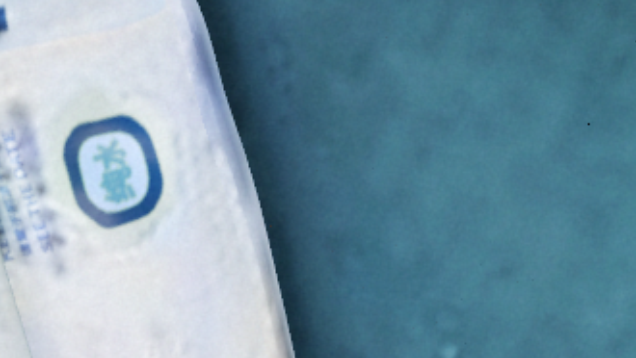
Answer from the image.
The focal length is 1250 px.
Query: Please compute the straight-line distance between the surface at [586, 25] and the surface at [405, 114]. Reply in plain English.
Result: The surface at [586, 25] and the surface at [405, 114] are 0.053 m apart.
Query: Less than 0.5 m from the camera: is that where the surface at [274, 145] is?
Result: yes
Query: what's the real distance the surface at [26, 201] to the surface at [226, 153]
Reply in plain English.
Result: Between the surface at [26, 201] and the surface at [226, 153], the distance is 0.048 m.
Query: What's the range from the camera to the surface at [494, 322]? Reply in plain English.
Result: The range from the camera to the surface at [494, 322] is 0.353 m.
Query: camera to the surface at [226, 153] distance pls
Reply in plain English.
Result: Looking through the camera, the surface at [226, 153] is about 0.297 m away.
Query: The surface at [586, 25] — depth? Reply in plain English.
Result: Measured from the camera, the surface at [586, 25] is 0.330 m away.
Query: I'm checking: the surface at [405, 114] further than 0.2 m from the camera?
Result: yes
